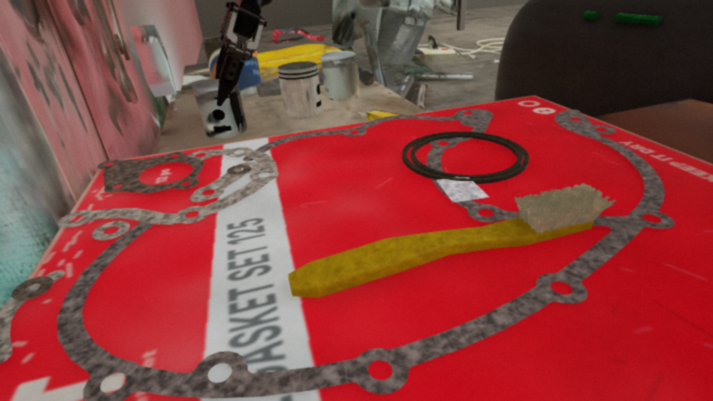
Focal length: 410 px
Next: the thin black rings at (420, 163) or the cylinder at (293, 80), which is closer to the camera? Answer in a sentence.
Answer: In the comparison between the thin black rings at (420, 163) and the cylinder at (293, 80), the closer to the camera is the thin black rings.
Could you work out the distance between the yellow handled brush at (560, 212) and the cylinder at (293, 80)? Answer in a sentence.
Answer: The estimated distance from the cylinder at (293, 80) to the yellow handled brush at (560, 212) is 47.5 centimetres.
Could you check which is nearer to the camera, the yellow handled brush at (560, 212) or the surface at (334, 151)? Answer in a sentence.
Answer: In the comparison between the yellow handled brush at (560, 212) and the surface at (334, 151), the closer to the camera is the yellow handled brush at (560, 212).
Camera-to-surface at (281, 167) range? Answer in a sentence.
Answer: The estimated depth of the surface at (281, 167) from the camera is 22.4 centimetres.
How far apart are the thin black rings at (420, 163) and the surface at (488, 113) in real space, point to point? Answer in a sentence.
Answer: Taking depth into account, the thin black rings at (420, 163) and the surface at (488, 113) are 9.7 centimetres apart.
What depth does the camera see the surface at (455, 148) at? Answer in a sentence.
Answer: The surface at (455, 148) sits 23.3 centimetres from the camera.
